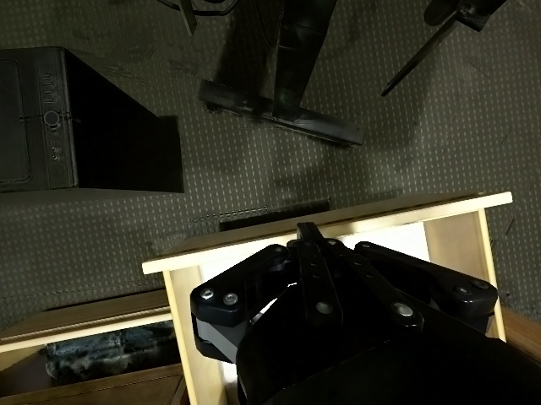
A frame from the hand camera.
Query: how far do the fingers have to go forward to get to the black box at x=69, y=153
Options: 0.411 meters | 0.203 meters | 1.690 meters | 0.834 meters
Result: 0.203 meters
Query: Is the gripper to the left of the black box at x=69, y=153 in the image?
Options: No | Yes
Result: No
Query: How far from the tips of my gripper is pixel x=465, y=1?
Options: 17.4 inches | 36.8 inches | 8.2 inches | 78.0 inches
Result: 8.2 inches
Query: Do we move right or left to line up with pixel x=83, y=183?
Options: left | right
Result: left
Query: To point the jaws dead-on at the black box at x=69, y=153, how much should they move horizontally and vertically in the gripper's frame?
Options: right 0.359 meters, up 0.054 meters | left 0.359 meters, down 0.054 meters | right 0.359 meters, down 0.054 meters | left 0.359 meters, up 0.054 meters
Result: left 0.359 meters, up 0.054 meters
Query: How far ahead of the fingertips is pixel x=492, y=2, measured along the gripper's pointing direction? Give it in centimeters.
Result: 1.7 centimeters.
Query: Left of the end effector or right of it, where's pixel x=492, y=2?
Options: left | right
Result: right
